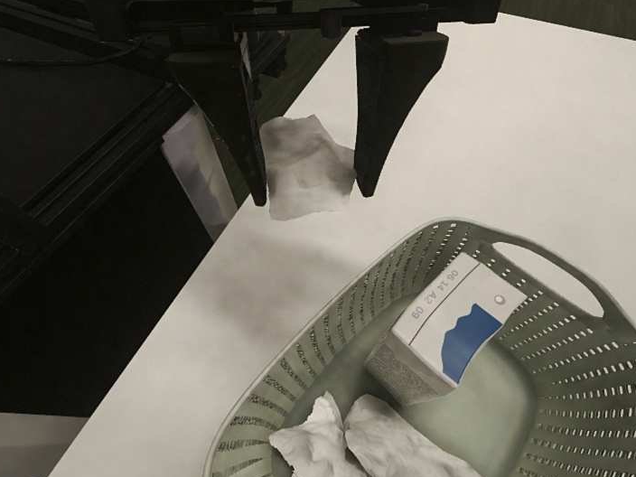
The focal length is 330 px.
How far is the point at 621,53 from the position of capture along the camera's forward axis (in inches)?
18.10

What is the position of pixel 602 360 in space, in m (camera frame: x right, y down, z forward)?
(0.166, 0.072, 0.188)

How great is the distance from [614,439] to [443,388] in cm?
10.3

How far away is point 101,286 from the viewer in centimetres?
43.9

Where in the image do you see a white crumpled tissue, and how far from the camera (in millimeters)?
[406,453], 201 millimeters

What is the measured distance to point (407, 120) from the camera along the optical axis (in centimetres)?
39.1

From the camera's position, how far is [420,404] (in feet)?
0.764

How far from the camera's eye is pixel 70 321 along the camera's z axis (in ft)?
1.357

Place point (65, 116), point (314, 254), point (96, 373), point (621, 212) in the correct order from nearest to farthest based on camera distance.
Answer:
point (314, 254) → point (621, 212) → point (65, 116) → point (96, 373)

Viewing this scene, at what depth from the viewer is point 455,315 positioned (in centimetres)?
15.7

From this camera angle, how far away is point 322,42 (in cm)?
182.5

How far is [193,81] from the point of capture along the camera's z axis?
0.112m

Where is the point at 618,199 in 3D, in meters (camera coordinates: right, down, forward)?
(0.305, -0.040, 0.329)

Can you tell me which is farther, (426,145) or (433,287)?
(426,145)

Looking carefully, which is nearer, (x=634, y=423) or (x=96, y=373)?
(x=634, y=423)

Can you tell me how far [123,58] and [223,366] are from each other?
0.455 m

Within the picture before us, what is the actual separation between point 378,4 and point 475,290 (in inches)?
5.21

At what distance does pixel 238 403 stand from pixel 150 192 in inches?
15.30
